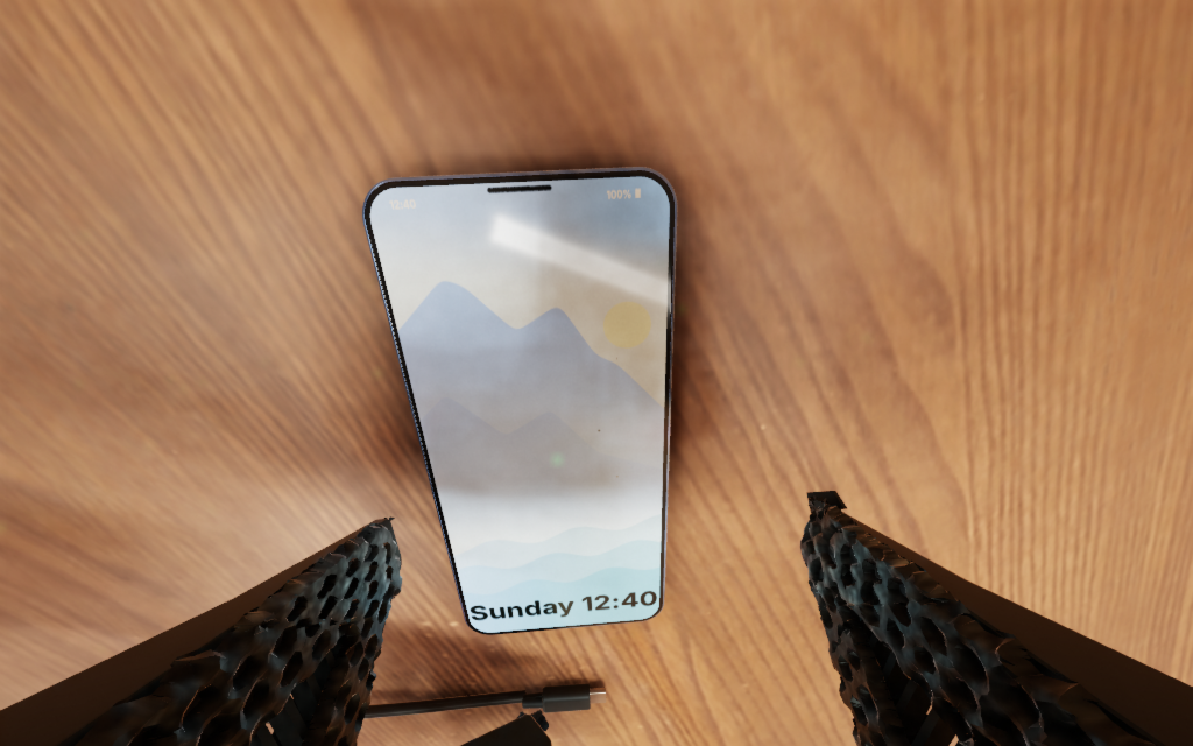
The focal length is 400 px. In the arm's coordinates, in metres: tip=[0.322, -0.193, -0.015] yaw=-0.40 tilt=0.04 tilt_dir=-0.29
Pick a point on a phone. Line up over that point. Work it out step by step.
Phone: at (579, 286)
Where the gripper would land: (595, 461)
Error right in the picture ≈ -0.003 m
Error up in the picture ≈ 0.054 m
Picture right, in the arm's axes = (cos(yaw), sin(yaw)) = (cos(-0.40), sin(-0.40)) = (0.921, -0.389)
Picture up, in the arm's axes = (-sin(yaw), cos(yaw)) = (0.389, 0.921)
Move = error right * picture right + error up * picture up = -0.003 * (0.921, -0.389) + 0.054 * (0.389, 0.921) = (0.018, 0.051) m
Goal = tip + move = (0.322, -0.193) + (0.018, 0.051) = (0.340, -0.142) m
Length of the move = sqrt(0.018^2 + 0.051^2) = 0.054 m
Lined up before the move (within 0.02 m)? 0.054 >= 0.02, so no
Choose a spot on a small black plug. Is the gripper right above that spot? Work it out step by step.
Small black plug: at (570, 695)
Where the gripper would land: (595, 461)
Error right in the picture ≈ -0.013 m
Error up in the picture ≈ -0.124 m
Picture right, in the arm's axes = (cos(yaw), sin(yaw)) = (cos(-0.40), sin(-0.40)) = (0.921, -0.389)
Picture up, in the arm's axes = (-sin(yaw), cos(yaw)) = (0.389, 0.921)
Move = error right * picture right + error up * picture up = -0.013 * (0.921, -0.389) + (-0.124) * (0.389, 0.921) = (-0.060, -0.109) m
Goal = tip + move = (0.322, -0.193) + (-0.060, -0.109) = (0.262, -0.302) m
Length of the move = sqrt((-0.060)^2 + (-0.109)^2) = 0.124 m
Lined up (within 0.02 m)? 0.124 >= 0.02, so no
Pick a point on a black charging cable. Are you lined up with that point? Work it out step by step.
Black charging cable: at (396, 708)
Where the gripper would land: (595, 461)
Error right in the picture ≈ -0.087 m
Error up in the picture ≈ -0.125 m
Picture right, in the arm's axes = (cos(yaw), sin(yaw)) = (cos(-0.40), sin(-0.40)) = (0.921, -0.389)
Picture up, in the arm's axes = (-sin(yaw), cos(yaw)) = (0.389, 0.921)
Move = error right * picture right + error up * picture up = -0.087 * (0.921, -0.389) + (-0.125) * (0.389, 0.921) = (-0.129, -0.081) m
Goal = tip + move = (0.322, -0.193) + (-0.129, -0.081) = (0.193, -0.274) m
Length of the move = sqrt((-0.129)^2 + (-0.081)^2) = 0.152 m
Lined up (within 0.02 m)? 0.152 >= 0.02, so no
